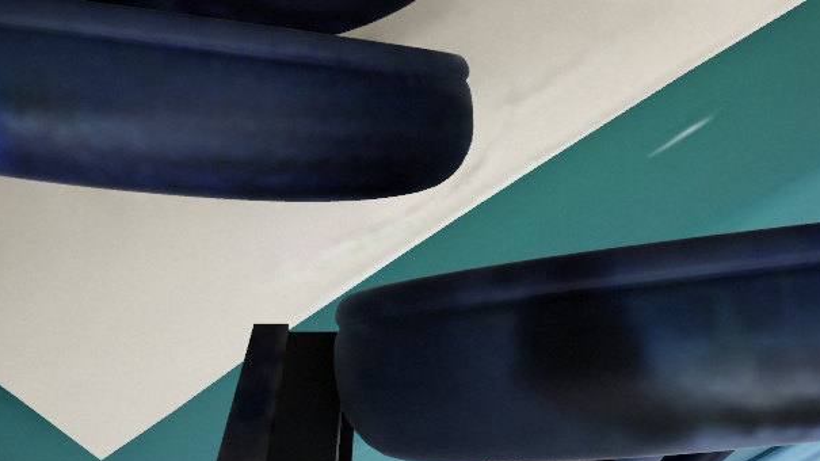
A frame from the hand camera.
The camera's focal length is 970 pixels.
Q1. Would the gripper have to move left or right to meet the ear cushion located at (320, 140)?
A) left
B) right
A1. A)

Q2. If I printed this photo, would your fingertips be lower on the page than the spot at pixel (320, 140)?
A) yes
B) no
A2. A)

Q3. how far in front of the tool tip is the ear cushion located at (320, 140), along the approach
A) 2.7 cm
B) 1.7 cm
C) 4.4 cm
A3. B)

